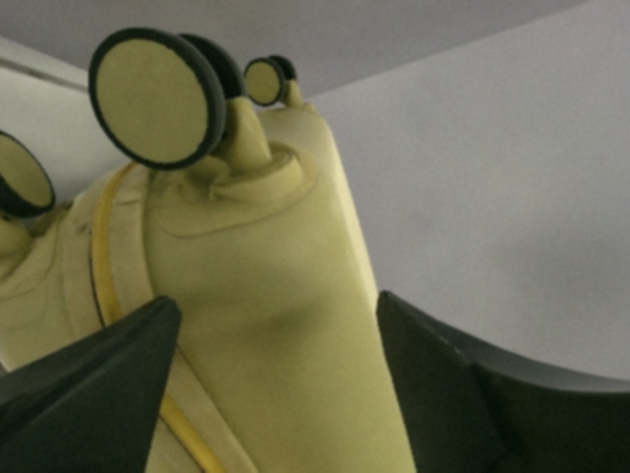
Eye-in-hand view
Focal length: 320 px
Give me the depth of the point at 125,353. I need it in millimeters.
93 mm
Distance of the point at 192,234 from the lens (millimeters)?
145 mm
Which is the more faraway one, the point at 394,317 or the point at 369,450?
The point at 369,450
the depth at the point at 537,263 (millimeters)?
748 mm
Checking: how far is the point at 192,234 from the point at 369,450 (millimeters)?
178 mm
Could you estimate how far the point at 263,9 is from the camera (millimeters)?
341 mm
